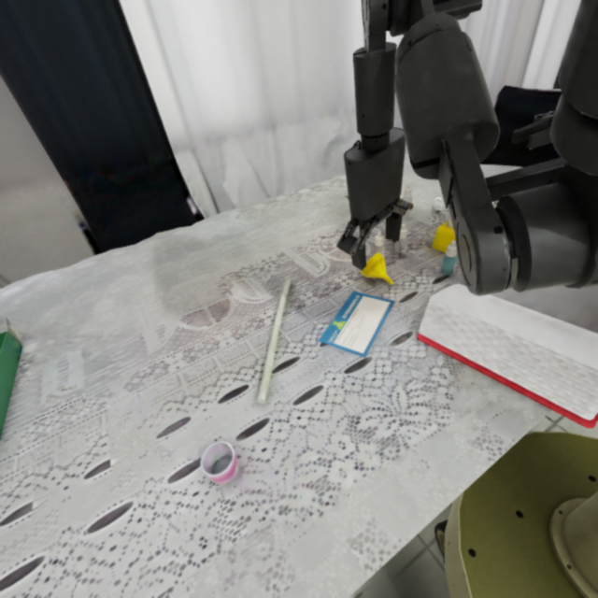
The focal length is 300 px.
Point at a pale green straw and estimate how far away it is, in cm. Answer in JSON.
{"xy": [263, 391], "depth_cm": 41.3}
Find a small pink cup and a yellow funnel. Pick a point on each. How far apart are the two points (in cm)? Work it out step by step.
Small pink cup: pixel (217, 457), depth ≈ 35.5 cm
Yellow funnel: pixel (375, 263), depth ≈ 56.6 cm
Gap in the image plane ≈ 34.9 cm
Depth gap = 56.6 − 35.5 = 21.1 cm
Total distance = √(gap in the image plane² + depth gap²) = √(34.9² + 21.1²) = 40.8 cm
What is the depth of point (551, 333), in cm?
37.9
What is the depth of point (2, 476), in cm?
37.8
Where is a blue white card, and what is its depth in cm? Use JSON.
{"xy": [366, 320], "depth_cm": 51.0}
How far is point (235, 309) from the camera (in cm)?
58.1
